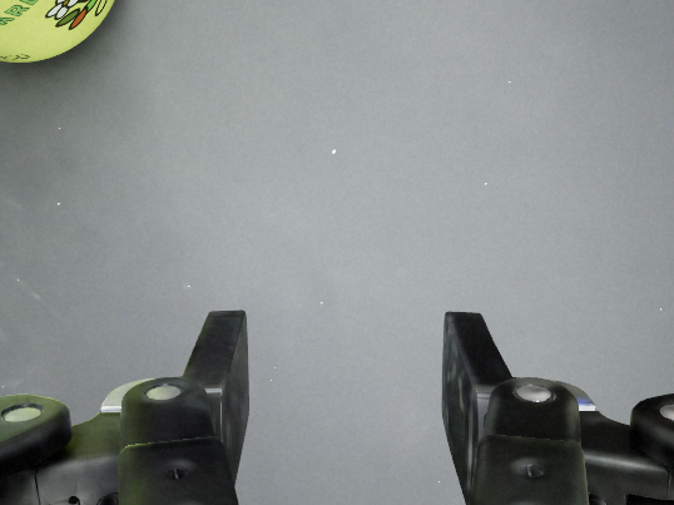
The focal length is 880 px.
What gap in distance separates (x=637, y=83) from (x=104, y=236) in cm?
22.0

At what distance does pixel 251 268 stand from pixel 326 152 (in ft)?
0.181

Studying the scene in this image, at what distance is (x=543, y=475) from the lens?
0.310ft

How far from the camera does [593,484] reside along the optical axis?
11.9 cm

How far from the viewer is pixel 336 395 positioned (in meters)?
0.355

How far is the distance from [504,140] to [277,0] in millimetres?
106

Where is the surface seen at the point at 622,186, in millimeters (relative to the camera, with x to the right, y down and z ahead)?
(113, -26, 350)

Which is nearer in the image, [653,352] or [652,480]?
[652,480]

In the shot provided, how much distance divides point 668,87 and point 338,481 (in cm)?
20.5

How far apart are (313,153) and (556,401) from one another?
23.9 centimetres

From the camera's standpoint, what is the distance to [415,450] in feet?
1.169

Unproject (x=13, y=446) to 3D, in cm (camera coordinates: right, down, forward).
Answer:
(-4.0, 2.4, 11.0)

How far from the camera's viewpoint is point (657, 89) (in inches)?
13.70

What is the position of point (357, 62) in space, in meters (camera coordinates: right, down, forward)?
(0.008, -0.075, 0.349)

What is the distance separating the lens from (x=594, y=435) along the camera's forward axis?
123mm

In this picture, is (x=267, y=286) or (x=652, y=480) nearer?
(x=652, y=480)

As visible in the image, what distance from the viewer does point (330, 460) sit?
0.357 m

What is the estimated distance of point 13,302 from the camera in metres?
0.355

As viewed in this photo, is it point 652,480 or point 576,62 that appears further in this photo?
point 576,62

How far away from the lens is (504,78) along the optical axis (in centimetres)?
34.8

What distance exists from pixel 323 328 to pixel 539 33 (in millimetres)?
145
